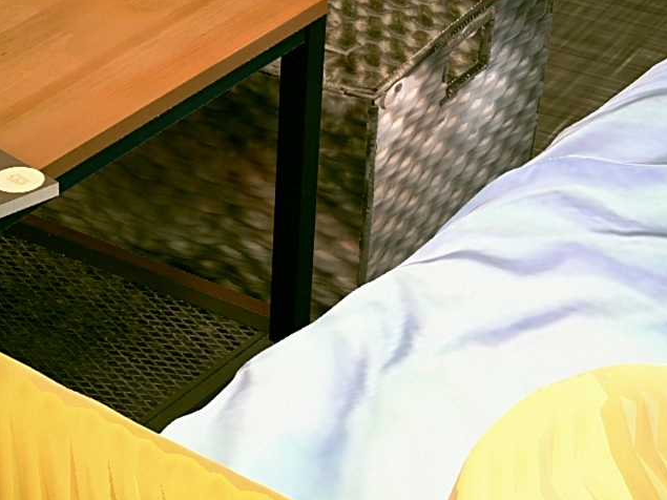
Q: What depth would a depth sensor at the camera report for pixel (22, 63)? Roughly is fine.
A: Roughly 2.5 meters from the viewpoint.
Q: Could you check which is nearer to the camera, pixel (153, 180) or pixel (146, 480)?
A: That's pixel (146, 480).
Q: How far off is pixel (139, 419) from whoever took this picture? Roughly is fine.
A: That's 2.7 meters.
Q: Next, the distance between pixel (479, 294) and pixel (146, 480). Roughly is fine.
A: Looks like 0.6 meters.
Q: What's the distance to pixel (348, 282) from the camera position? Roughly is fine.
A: 2.8 meters.
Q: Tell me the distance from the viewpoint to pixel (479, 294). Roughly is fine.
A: Approximately 2.3 meters.
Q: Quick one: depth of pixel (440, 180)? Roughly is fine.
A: That's 2.9 meters.
